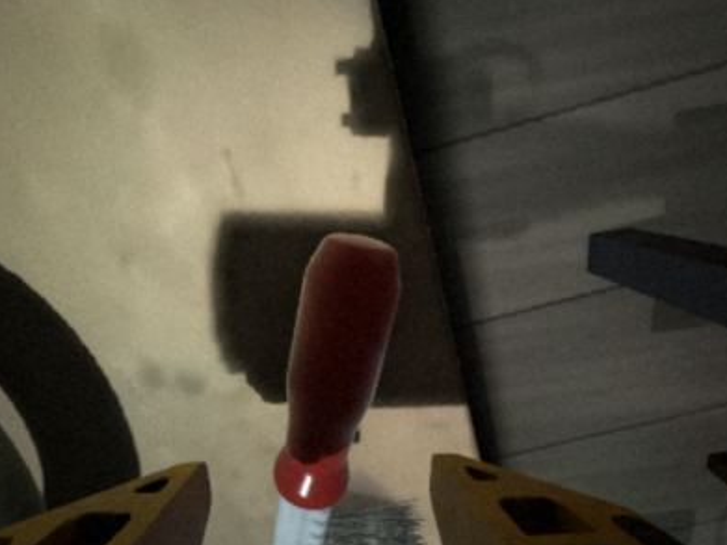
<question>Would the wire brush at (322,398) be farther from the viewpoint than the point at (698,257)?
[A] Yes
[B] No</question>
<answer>B</answer>
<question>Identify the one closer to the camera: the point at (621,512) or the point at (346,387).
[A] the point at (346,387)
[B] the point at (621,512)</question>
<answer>B</answer>
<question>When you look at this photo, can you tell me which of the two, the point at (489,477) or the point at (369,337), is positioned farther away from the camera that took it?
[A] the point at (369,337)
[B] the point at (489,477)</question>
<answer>A</answer>
